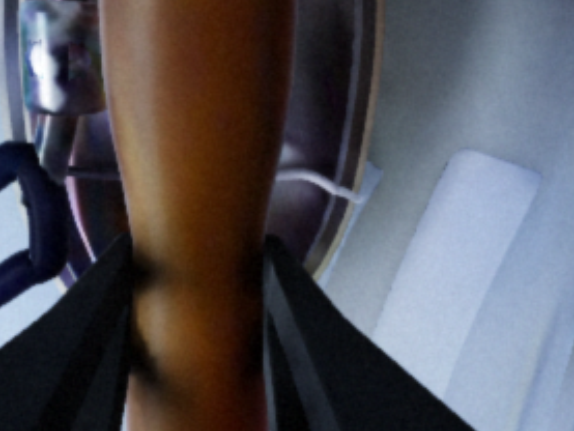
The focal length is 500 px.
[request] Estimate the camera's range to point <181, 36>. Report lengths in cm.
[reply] Looks like 7.1 cm.
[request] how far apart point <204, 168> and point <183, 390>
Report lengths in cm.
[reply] Roughly 4.4 cm in a straight line.
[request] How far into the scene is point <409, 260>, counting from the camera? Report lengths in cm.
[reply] Around 27.0 cm.
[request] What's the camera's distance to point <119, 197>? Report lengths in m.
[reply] Around 0.154 m.
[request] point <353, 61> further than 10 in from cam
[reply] no
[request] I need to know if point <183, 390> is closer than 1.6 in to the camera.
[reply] no
